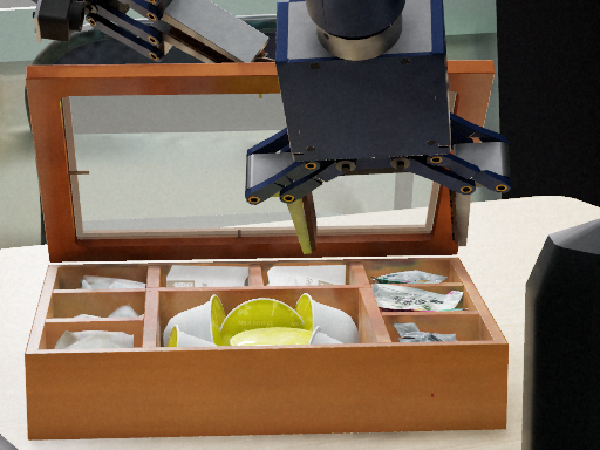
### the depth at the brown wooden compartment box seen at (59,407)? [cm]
Close to 104.6 centimetres.

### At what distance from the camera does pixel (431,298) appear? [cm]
Roughly 115.7 centimetres from the viewpoint.

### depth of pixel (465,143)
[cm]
About 103.3 centimetres.

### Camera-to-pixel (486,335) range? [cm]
About 108.6 centimetres.

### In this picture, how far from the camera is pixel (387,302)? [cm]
I'd estimate 115.2 centimetres.

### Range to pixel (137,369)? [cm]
104.4 centimetres.

